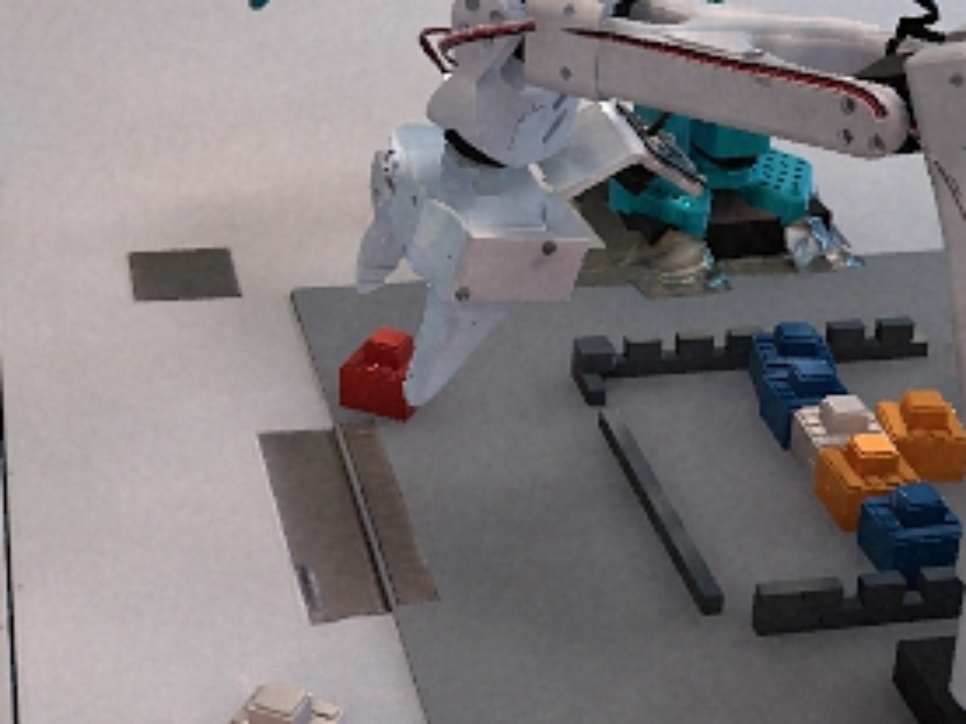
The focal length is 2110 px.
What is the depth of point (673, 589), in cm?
79.9
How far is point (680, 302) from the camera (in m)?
1.024
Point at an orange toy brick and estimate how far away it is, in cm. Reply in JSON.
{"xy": [848, 470], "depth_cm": 84.0}
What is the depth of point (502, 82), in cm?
70.8
